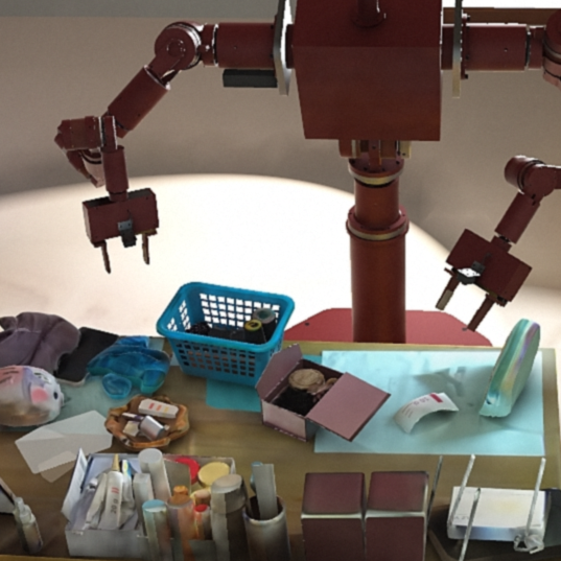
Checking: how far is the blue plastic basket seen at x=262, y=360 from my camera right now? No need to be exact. ~2.6 m.
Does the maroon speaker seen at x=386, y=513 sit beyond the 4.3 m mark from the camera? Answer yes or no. No.
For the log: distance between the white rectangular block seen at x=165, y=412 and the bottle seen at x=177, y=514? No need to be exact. ~0.4 m.
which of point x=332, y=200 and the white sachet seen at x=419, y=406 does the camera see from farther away Point x=332, y=200.
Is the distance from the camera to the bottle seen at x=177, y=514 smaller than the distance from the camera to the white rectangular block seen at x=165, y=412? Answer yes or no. Yes.
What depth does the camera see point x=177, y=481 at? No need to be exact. ~2.3 m.
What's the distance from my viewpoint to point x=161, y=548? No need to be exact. ~2.2 m.
